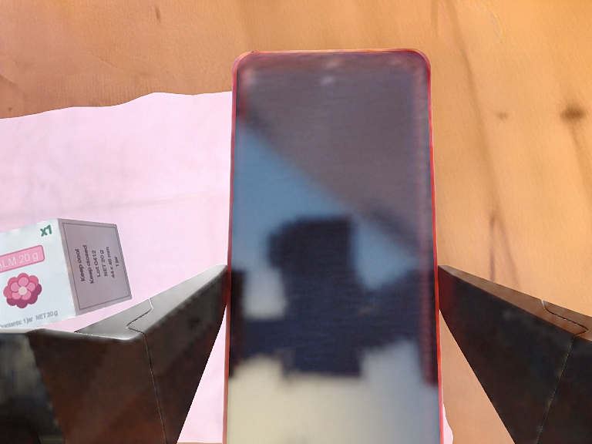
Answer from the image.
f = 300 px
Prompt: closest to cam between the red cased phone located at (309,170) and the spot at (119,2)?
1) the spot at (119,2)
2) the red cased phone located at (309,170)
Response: 2) the red cased phone located at (309,170)

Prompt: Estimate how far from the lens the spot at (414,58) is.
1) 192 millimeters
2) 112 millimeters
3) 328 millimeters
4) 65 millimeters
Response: 2) 112 millimeters

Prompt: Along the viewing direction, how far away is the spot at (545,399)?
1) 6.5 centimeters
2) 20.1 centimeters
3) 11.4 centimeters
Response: 1) 6.5 centimeters

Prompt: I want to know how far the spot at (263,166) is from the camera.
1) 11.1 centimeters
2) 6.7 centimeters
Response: 1) 11.1 centimeters

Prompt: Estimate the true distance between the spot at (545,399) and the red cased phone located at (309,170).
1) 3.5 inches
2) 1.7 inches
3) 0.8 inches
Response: 1) 3.5 inches

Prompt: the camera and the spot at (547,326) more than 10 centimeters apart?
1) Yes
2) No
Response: 2) No

